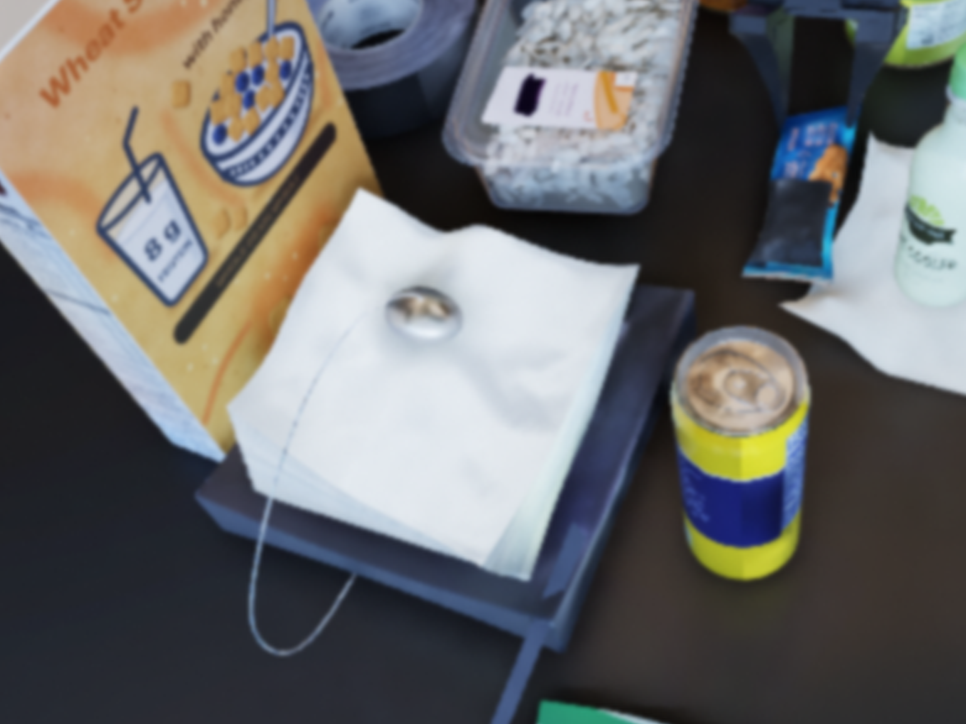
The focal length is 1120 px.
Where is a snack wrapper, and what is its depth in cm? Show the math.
Location: (809, 211)
Endpoints: (768, 187), (839, 198)
Span in pixels = √((839 - 768)² + (198 - 187)²) = 72 px
Physical span ≈ 4.3 cm
Distance = focal length · physical span / span in pixels = 1120 · 4.3 / 72 = 66.9 cm
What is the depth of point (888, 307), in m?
0.64
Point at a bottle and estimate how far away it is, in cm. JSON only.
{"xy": [945, 174], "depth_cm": 55.1}
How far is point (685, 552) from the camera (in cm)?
57.9
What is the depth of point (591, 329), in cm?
57.1
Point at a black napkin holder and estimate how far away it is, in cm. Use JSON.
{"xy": [233, 502], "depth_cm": 59.8}
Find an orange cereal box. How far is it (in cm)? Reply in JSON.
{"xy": [102, 100], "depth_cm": 48.9}
